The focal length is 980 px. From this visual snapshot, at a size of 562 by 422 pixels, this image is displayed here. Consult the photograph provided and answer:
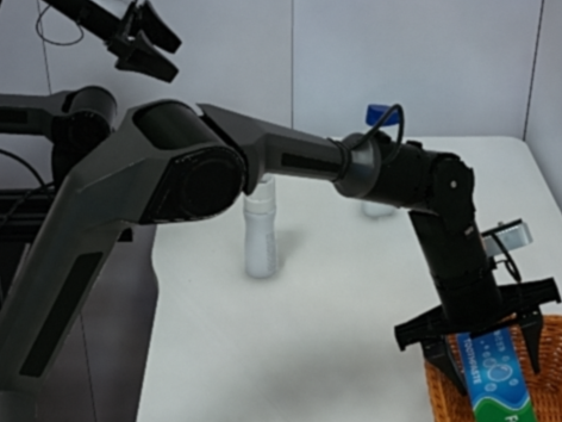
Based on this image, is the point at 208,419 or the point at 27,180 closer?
the point at 208,419

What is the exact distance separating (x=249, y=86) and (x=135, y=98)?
0.193 m

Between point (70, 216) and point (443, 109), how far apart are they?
1.051 m

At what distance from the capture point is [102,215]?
718 mm

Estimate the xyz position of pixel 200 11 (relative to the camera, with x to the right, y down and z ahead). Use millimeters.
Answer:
(-128, -319, 1573)

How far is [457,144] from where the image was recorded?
1654 mm

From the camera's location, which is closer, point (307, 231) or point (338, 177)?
point (338, 177)

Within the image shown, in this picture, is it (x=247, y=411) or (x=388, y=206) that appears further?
(x=388, y=206)

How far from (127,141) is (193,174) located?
6.0 cm

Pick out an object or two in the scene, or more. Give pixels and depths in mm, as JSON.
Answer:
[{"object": "white bottle", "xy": [264, 258], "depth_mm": 1287}]

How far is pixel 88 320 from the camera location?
1878mm

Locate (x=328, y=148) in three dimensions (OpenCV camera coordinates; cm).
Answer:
(3.9, -5.1, 80.3)

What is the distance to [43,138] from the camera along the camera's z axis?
1.687 metres

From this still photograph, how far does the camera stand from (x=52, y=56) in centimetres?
161.2

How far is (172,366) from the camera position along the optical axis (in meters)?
1.148

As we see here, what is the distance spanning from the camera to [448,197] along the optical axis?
2.841 feet

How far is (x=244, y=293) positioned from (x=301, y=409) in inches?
9.30

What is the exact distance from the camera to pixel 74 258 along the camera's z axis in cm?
72.8
